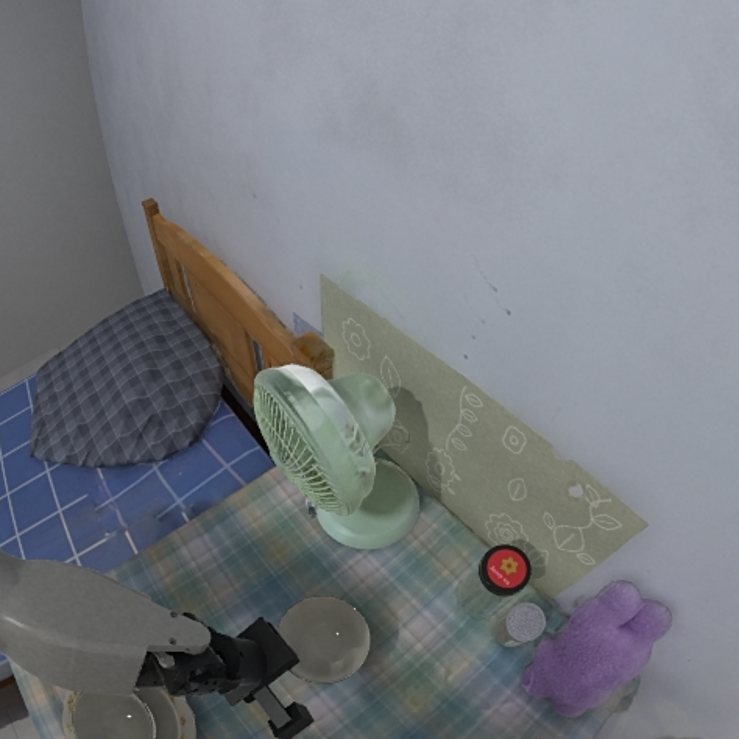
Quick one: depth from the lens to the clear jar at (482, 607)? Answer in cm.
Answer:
55.8
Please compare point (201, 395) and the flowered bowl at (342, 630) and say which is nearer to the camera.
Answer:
flowered bowl at (342, 630)
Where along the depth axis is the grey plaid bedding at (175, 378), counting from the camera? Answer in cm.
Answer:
120.3
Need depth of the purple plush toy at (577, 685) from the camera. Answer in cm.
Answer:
44.1
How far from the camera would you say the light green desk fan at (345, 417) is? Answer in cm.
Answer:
49.6
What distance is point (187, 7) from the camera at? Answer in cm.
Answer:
61.5
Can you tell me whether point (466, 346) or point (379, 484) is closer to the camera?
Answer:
point (466, 346)
